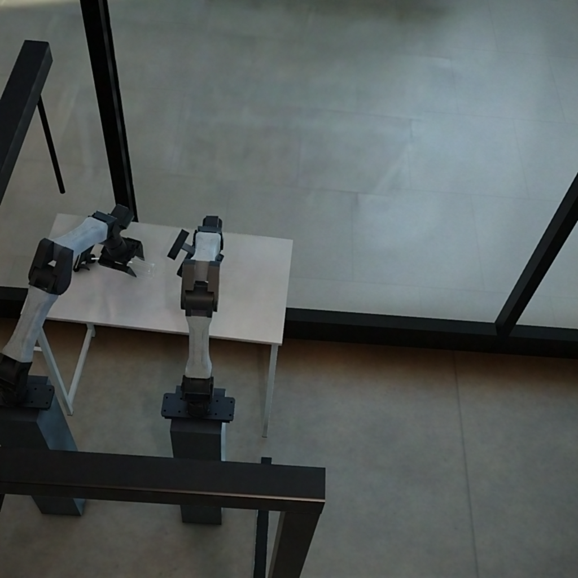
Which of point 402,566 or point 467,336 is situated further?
point 467,336

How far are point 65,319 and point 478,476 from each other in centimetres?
165.1

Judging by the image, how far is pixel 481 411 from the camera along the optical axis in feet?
9.733

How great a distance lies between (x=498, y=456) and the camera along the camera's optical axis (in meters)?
2.857

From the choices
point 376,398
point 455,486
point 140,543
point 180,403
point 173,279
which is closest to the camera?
point 180,403

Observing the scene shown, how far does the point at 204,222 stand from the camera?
6.830 feet

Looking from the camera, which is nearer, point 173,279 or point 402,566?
point 173,279

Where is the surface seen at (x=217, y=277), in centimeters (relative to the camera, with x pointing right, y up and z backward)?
(-17.6, 2.8, -177.7)

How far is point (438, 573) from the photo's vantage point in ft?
8.462

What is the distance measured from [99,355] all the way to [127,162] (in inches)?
38.16

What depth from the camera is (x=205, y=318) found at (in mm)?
1804

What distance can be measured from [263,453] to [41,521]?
0.832 metres

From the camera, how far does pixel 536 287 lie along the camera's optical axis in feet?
8.992

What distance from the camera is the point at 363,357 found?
3.075m

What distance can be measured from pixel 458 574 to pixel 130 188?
1.770m

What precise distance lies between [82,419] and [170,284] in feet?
2.737

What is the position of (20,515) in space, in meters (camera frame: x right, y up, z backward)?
(-0.954, -0.804, -2.589)

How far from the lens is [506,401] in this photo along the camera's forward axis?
3003 millimetres

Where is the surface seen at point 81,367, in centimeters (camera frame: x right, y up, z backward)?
(-82.1, -30.9, -288.0)

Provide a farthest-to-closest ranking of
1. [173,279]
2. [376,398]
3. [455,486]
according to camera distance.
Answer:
[376,398] → [455,486] → [173,279]

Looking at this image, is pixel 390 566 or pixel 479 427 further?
pixel 479 427

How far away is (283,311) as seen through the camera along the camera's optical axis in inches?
90.24

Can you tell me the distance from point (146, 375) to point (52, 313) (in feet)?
2.589
